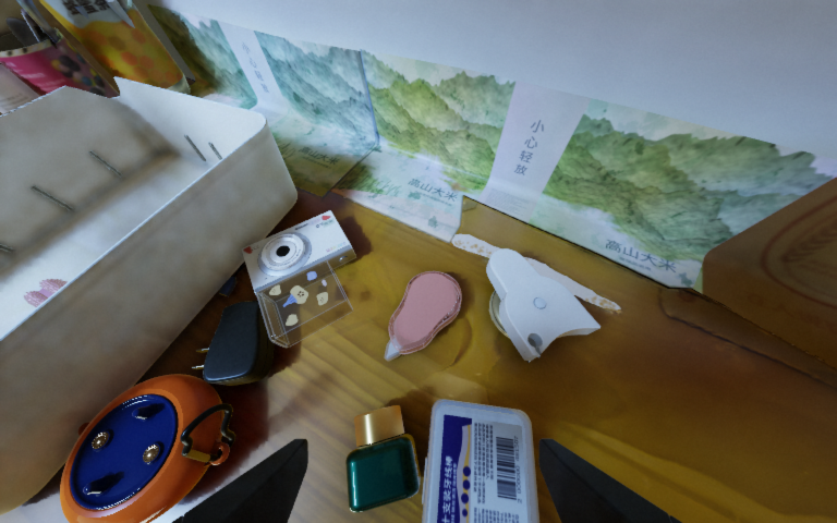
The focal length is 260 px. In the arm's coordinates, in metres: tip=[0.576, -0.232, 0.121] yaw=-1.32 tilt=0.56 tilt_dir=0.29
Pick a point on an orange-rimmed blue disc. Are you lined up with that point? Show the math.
Orange-rimmed blue disc: at (161, 458)
Spot straight below the gripper: (424, 433)
Error right in the image ≈ -0.152 m
Error up in the image ≈ -0.011 m
Image right, in the arm's axes = (cos(yaw), sin(yaw)) = (cos(-1.32), sin(-1.32)) = (0.248, -0.969)
Image up, in the arm's axes = (-sin(yaw), cos(yaw)) = (0.969, 0.248)
Move = error right × image right + error up × image up = -0.152 × (0.248, -0.969) + (-0.011) × (0.969, 0.248) = (-0.048, 0.145) m
Target = tip + move = (0.576, -0.232) + (-0.048, 0.145) = (0.528, -0.087) m
Length of the move = √((-0.048)² + 0.145²) = 0.153 m
Lined up (within 0.02 m)? 0.153 ≥ 0.02, so no
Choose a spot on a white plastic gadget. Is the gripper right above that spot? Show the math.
White plastic gadget: at (529, 319)
Spot straight below the gripper: (424, 433)
Error right in the image ≈ 0.077 m
Error up in the image ≈ 0.070 m
Image right, in the arm's axes = (cos(yaw), sin(yaw)) = (cos(-1.32), sin(-1.32)) = (0.248, -0.969)
Image up, in the arm's axes = (-sin(yaw), cos(yaw)) = (0.969, 0.248)
Move = error right × image right + error up × image up = 0.077 × (0.248, -0.969) + 0.070 × (0.969, 0.248) = (0.087, -0.057) m
Target = tip + move = (0.576, -0.232) + (0.087, -0.057) = (0.663, -0.289) m
Length of the move = √(0.087² + (-0.057)²) = 0.104 m
Lined up (within 0.02 m)? 0.104 ≥ 0.02, so no
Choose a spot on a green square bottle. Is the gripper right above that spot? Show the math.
Green square bottle: at (398, 478)
Spot straight below the gripper: (424, 433)
Error right in the image ≈ -0.014 m
Error up in the image ≈ -0.018 m
Image right, in the arm's axes = (cos(yaw), sin(yaw)) = (cos(-1.32), sin(-1.32)) = (0.248, -0.969)
Image up, in the arm's axes = (-sin(yaw), cos(yaw)) = (0.969, 0.248)
Move = error right × image right + error up × image up = -0.014 × (0.248, -0.969) + (-0.018) × (0.969, 0.248) = (-0.021, 0.009) m
Target = tip + move = (0.576, -0.232) + (-0.021, 0.009) = (0.555, -0.223) m
Length of the move = √((-0.021)² + 0.009²) = 0.023 m
Lined up (within 0.02 m)? 0.023 ≥ 0.02, so no
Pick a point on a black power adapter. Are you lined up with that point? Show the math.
Black power adapter: at (237, 330)
Spot straight below the gripper: (424, 433)
Error right in the image ≈ -0.143 m
Error up in the image ≈ 0.068 m
Image right, in the arm's axes = (cos(yaw), sin(yaw)) = (cos(-1.32), sin(-1.32)) = (0.248, -0.969)
Image up, in the arm's axes = (-sin(yaw), cos(yaw)) = (0.969, 0.248)
Move = error right × image right + error up × image up = -0.143 × (0.248, -0.969) + 0.068 × (0.969, 0.248) = (0.030, 0.155) m
Target = tip + move = (0.576, -0.232) + (0.030, 0.155) = (0.606, -0.077) m
Length of the move = √(0.030² + 0.155²) = 0.158 m
Lined up (within 0.02 m)? 0.158 ≥ 0.02, so no
